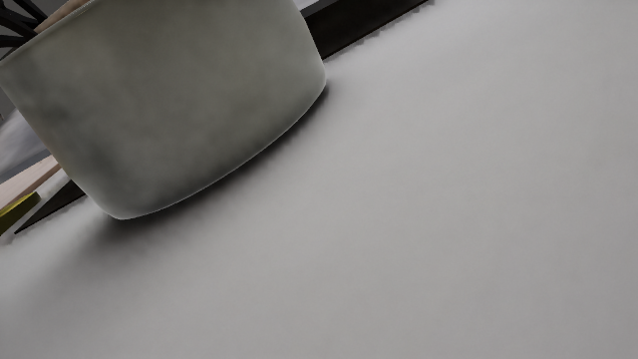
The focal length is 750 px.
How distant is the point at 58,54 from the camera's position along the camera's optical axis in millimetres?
181

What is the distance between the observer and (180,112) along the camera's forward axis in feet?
0.608

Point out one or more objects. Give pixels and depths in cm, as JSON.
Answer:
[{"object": "flat yellow block", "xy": [16, 209], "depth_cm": 32.9}, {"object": "grey cup", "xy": [153, 122], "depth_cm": 18.5}]

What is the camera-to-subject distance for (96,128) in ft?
0.618

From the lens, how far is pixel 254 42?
0.630 ft

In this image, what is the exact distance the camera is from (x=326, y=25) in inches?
12.61

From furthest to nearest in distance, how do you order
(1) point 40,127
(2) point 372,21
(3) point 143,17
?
(2) point 372,21
(1) point 40,127
(3) point 143,17

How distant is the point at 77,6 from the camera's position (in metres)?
0.697

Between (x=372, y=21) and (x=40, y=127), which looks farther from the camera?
(x=372, y=21)

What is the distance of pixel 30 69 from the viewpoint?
18.5 cm

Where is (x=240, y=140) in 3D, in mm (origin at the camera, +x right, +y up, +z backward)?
(-20, 10, -192)

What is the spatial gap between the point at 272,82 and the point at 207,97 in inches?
0.73

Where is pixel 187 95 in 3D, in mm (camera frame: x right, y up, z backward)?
(-32, 21, -185)

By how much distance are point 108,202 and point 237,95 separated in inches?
1.96

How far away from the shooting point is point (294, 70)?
20.2cm

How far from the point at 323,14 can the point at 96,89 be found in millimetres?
189

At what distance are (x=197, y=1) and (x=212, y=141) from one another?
35 millimetres

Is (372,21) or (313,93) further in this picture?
(372,21)
